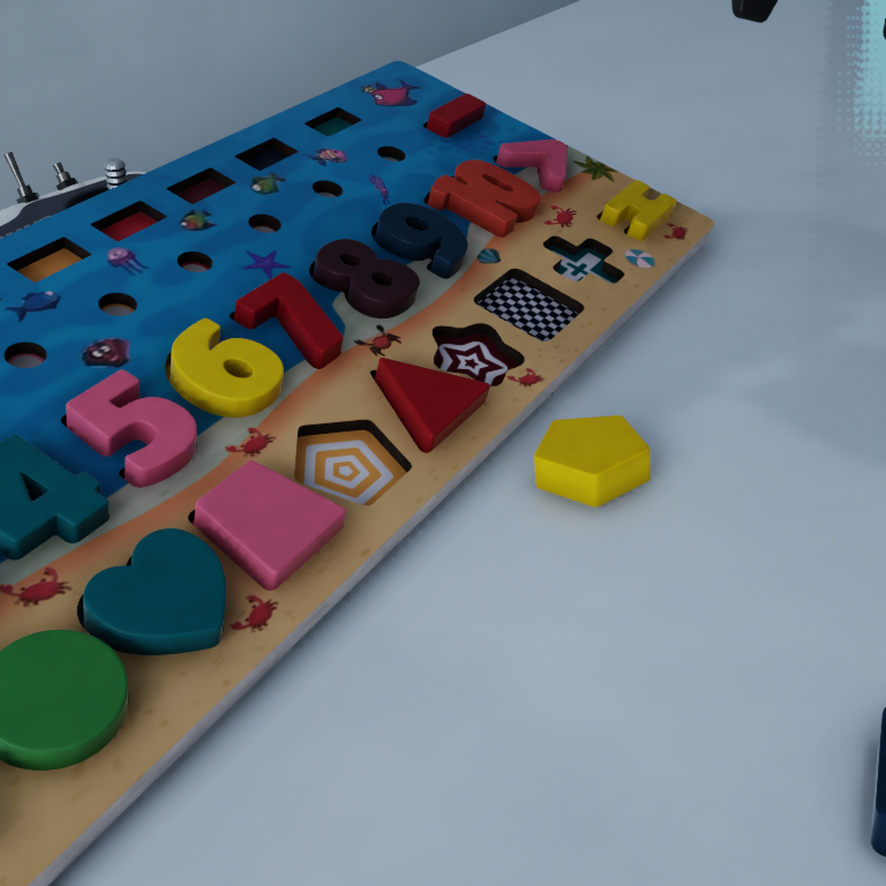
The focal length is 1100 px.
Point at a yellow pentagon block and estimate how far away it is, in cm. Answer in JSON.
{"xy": [616, 462], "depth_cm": 33.0}
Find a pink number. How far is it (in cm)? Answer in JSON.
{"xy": [120, 421], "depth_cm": 31.5}
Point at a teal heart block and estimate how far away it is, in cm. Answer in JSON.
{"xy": [147, 605], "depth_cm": 27.2}
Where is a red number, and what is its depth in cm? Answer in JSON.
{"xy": [327, 338], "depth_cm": 36.0}
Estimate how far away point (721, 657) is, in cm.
27.3
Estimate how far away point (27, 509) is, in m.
0.286
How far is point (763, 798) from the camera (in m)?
0.236
